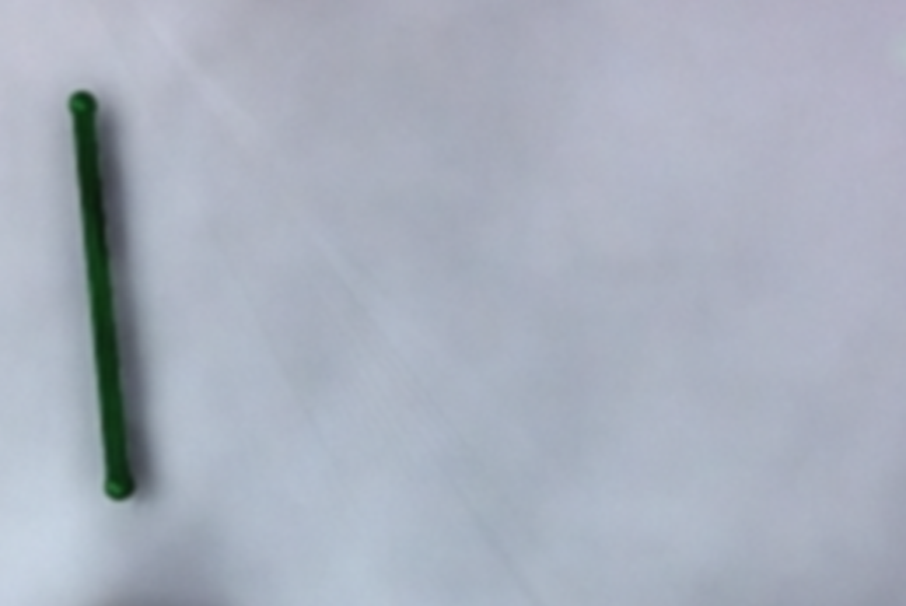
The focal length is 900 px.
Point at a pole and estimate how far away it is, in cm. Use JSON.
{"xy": [85, 117], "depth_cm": 16.9}
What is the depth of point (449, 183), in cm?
17.5
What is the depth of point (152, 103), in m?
0.17
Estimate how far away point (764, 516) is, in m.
0.17
